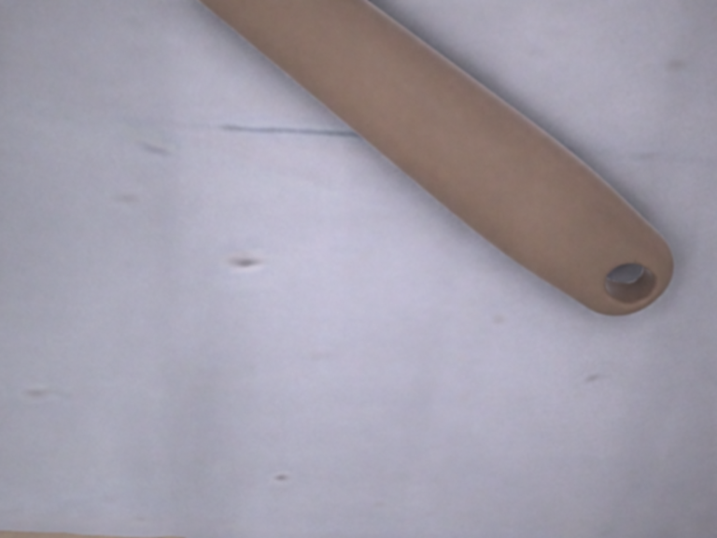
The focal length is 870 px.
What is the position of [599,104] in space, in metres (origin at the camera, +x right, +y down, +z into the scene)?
(0.048, -0.033, 0.171)

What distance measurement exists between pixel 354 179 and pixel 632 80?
5.8cm

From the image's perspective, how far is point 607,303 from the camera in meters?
0.181

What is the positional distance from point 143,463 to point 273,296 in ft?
0.218

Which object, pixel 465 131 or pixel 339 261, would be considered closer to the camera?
pixel 465 131

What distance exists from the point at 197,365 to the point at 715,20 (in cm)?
13.5

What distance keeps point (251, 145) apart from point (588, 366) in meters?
0.098

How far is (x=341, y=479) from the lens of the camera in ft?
0.765

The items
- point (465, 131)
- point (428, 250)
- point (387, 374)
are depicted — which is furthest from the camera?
point (387, 374)

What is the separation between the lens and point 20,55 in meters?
0.164

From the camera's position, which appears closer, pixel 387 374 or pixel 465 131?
pixel 465 131

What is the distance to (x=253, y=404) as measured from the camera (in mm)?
217

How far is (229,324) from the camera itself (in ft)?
0.662

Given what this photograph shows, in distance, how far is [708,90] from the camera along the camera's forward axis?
0.170 metres

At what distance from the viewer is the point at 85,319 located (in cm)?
20.1

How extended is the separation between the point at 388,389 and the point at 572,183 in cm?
7.6

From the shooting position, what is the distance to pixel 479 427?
0.729 feet

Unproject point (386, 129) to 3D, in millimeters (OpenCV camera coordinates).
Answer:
(5, -25, 156)

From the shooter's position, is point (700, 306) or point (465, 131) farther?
point (700, 306)

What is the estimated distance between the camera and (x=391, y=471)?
0.231 m

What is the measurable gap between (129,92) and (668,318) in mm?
130

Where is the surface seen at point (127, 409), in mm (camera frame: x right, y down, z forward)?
(-58, 35, 217)

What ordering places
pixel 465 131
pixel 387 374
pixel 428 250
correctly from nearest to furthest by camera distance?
pixel 465 131 < pixel 428 250 < pixel 387 374
